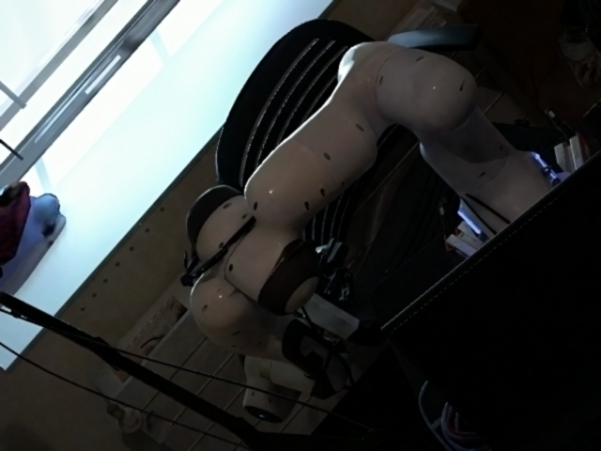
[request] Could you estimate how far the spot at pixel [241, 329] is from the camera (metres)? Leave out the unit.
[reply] 2.56
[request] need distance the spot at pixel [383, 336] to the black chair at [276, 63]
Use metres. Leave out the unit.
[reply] 0.57
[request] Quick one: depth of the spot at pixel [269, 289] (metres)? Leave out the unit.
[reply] 2.45
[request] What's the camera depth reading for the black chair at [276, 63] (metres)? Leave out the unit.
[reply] 3.34
